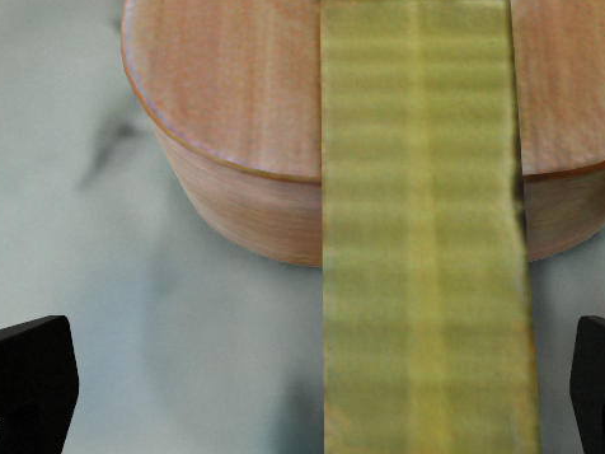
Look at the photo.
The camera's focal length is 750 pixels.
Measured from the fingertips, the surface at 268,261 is 118 millimetres away.
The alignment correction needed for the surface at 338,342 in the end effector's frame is 2 millimetres right and 18 millimetres down.
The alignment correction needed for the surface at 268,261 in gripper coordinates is 21 millimetres left and 38 millimetres down.
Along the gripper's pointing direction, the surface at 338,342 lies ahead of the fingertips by 31 millimetres.
